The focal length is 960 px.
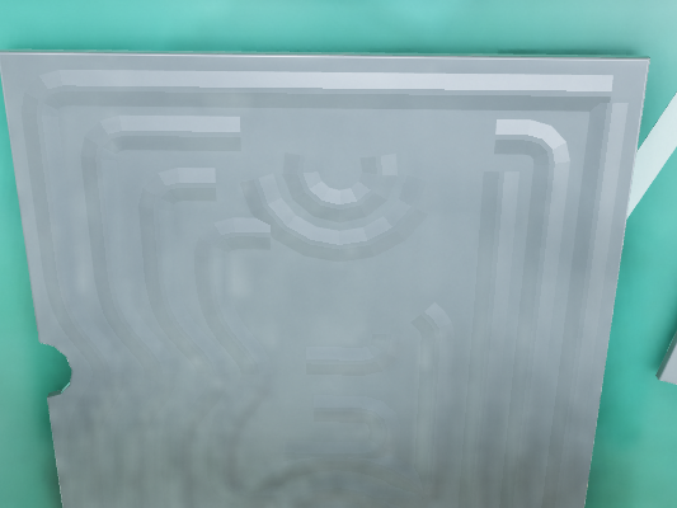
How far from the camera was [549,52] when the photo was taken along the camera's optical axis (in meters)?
0.104

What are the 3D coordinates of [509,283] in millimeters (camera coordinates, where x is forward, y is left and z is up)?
(113, -20, -4)

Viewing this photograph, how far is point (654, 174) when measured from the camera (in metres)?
0.109

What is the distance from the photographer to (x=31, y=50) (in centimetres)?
10.3

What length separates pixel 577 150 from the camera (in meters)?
0.106

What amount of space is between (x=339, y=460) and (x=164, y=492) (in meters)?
0.024

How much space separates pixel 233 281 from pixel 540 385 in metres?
0.040

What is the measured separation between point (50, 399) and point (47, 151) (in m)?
0.033

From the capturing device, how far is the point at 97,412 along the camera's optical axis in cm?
12.1

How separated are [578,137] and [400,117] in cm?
2.0

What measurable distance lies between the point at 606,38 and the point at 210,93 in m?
0.043

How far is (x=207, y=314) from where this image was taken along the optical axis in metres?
0.115

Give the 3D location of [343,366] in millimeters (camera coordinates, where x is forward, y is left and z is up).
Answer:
(118, -1, -14)

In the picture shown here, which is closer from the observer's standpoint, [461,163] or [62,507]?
[461,163]

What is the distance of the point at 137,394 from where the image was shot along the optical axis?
0.120m

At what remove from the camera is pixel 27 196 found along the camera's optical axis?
109 mm

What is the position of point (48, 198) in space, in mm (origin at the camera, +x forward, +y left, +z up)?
(109, 33, 6)

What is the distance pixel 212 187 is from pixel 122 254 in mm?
14

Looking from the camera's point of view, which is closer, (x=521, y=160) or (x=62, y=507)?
(x=521, y=160)

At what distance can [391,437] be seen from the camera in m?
0.122
